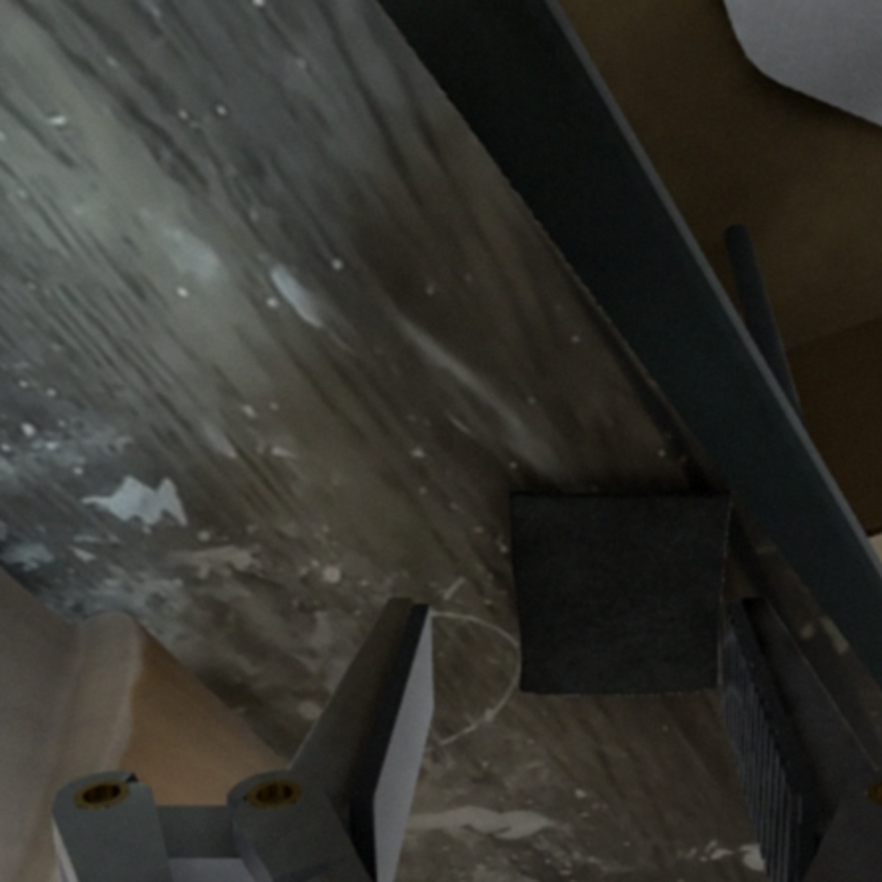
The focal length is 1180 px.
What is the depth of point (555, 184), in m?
0.214
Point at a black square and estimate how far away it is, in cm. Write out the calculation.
Location: (588, 573)
Opposite edges: (515, 594), (721, 592)
Apparent span = sqrt((721 - 515)^2 + (594 - 592)^2) = 206 px
Real span ≈ 3.7 cm
Depth = focal length * real span / apparent span = 1180 * 3.7 / 206 = 21.2 cm
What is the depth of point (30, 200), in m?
0.176
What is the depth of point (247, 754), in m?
0.195
